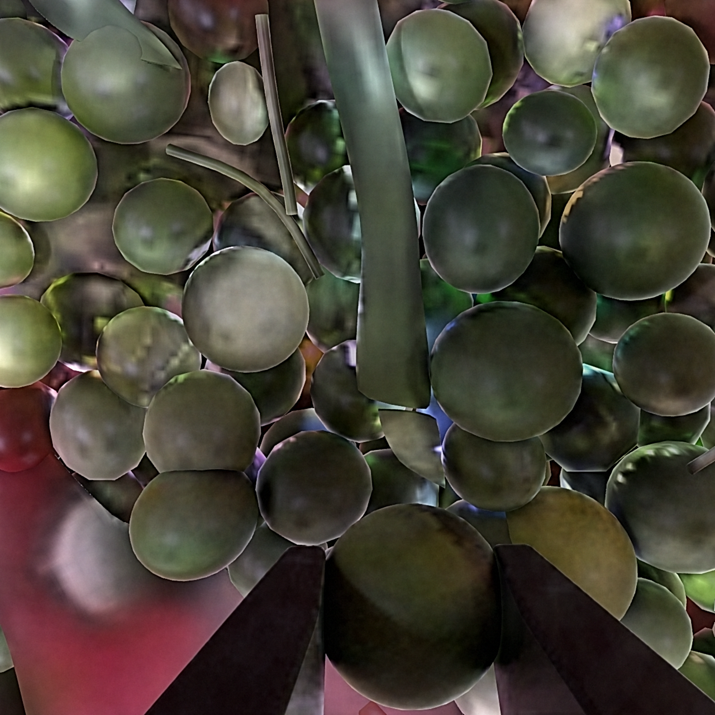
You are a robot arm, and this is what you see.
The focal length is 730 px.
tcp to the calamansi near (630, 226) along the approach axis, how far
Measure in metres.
~0.042 m.
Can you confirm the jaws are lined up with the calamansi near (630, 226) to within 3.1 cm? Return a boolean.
False
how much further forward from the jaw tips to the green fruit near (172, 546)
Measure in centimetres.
~2.6 cm.
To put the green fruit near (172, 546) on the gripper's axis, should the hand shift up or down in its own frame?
Down.
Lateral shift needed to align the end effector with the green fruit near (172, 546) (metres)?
Left: 0.033 m.
